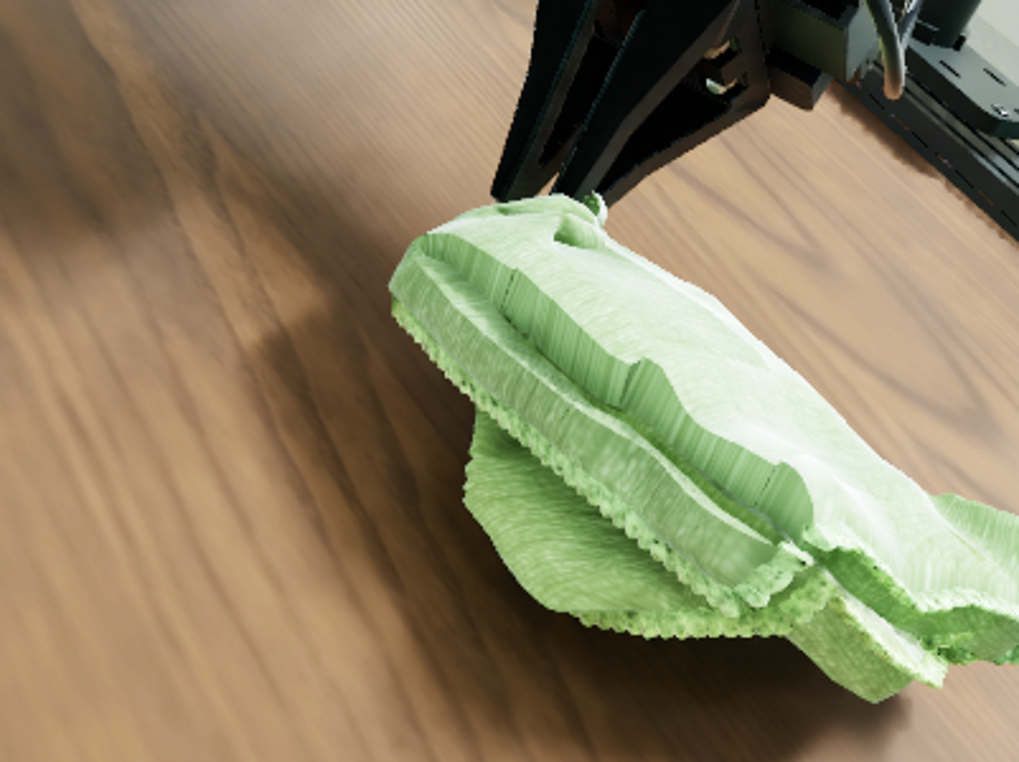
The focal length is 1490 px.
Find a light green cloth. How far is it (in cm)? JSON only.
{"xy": [743, 478], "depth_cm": 30.5}
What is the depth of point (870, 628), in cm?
30.2
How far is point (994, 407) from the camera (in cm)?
54.5
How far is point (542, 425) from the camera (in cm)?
31.8
